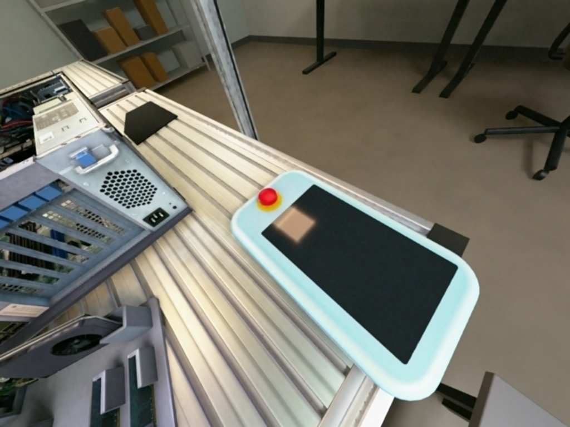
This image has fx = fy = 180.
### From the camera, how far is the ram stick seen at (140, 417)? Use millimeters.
I'd estimate 165 millimeters.

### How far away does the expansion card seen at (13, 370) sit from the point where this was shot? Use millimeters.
Approximately 167 millimeters.

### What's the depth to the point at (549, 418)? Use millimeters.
The point at (549, 418) sits about 321 millimeters away.

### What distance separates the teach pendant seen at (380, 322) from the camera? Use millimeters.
The teach pendant seen at (380, 322) sits about 159 millimeters away.

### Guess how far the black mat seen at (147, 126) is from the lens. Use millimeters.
Depth: 558 millimeters.

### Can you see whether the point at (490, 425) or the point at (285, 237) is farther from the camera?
The farther one is the point at (490, 425).

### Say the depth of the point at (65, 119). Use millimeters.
Roughly 232 millimeters.

